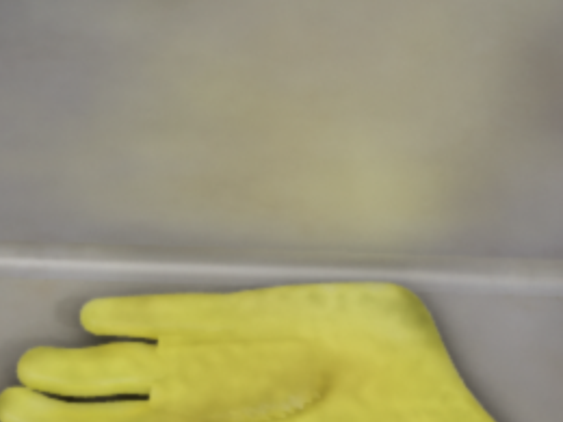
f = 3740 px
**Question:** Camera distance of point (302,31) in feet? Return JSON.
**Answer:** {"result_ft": 4.7}

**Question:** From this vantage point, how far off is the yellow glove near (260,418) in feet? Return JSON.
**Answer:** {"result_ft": 4.9}

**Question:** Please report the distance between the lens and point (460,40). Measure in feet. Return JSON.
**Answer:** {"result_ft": 4.7}

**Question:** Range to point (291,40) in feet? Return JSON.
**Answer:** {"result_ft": 4.7}

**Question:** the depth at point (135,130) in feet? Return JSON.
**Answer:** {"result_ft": 4.9}

